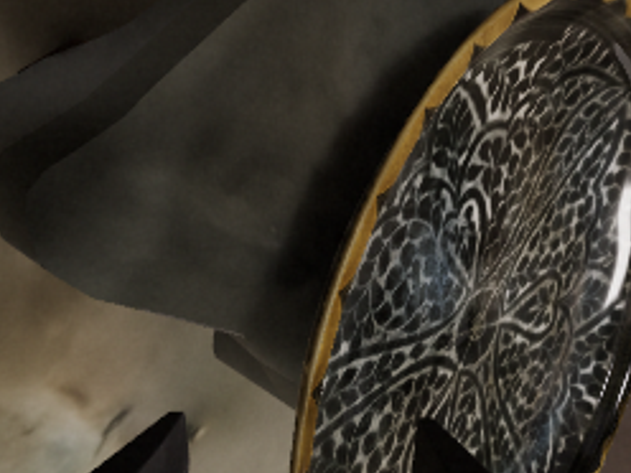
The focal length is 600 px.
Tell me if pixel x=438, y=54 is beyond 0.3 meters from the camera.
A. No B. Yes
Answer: A.
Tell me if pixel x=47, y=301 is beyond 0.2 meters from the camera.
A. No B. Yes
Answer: B.
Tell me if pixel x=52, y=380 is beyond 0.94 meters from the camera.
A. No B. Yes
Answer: A.
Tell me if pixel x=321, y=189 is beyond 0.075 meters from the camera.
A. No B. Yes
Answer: B.
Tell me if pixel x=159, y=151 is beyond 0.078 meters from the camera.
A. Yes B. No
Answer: A.
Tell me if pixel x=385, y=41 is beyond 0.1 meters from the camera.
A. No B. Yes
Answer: B.
